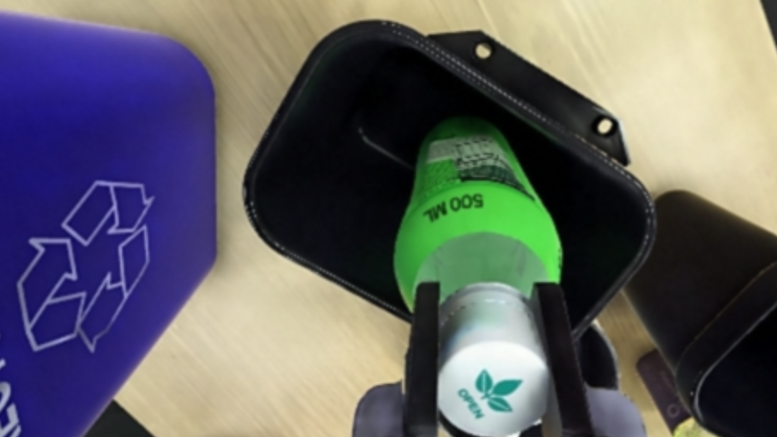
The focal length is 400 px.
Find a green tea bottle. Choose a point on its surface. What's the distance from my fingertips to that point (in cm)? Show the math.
Where the fingertips would meet: at (485, 298), depth ≈ 11.9 cm
Green tea bottle: at (454, 207), depth ≈ 13.7 cm
Ahead = object depth - fingertip depth = 13.7 - 11.9 = 1.8 cm
Right of the fingertips ≈ -0.9 cm
Down from the fingertips ≈ -2.5 cm
Straight-line distance = √(ahead² + right² + down²) = √(1.8² + (-0.9)² + (-2.5)²) = 3.2 cm
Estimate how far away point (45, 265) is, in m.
0.186
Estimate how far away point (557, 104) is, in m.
0.185
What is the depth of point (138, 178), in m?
0.243
